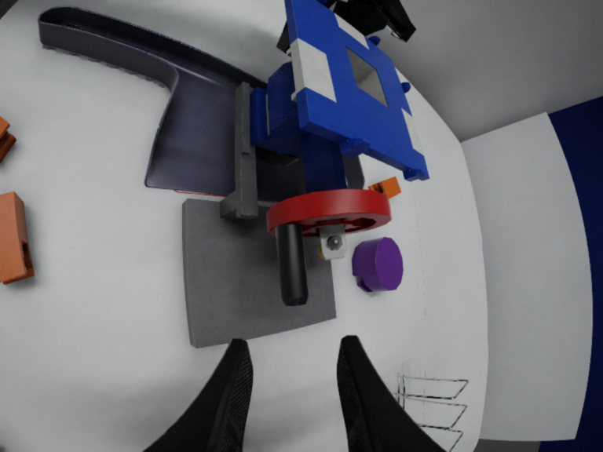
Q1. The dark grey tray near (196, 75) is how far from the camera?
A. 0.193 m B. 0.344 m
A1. A. 0.193 m

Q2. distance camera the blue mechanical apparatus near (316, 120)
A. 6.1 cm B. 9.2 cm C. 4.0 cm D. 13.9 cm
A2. B. 9.2 cm

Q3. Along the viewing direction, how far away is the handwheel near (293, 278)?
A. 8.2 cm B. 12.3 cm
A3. B. 12.3 cm

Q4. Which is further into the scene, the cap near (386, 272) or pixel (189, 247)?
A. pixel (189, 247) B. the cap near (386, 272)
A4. B. the cap near (386, 272)

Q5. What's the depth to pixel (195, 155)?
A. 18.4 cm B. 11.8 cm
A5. A. 18.4 cm

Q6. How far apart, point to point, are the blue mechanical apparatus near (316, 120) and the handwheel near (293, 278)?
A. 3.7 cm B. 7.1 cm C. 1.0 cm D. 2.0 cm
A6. B. 7.1 cm

